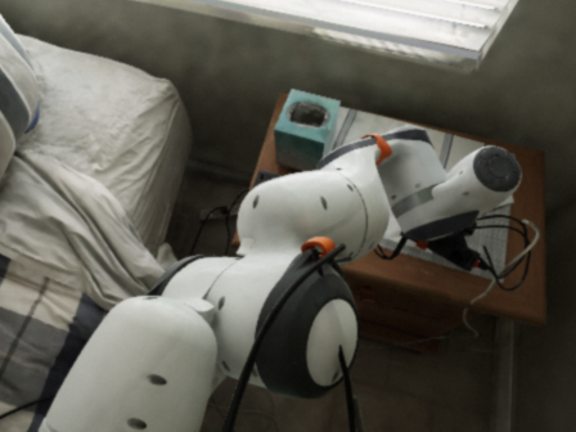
Nearer to camera: the teal tissue box at (293, 142), or the brown wooden furniture at (376, 311)?

The teal tissue box

Nearer to camera: pixel (160, 349), or pixel (457, 82)?

Pixel (160, 349)

Nearer to camera: pixel (241, 271), or pixel (88, 37)?

Pixel (241, 271)

Nearer to camera: pixel (475, 363), or pixel (554, 172)?

Pixel (554, 172)

depth from camera for pixel (121, 347)

30.0 cm

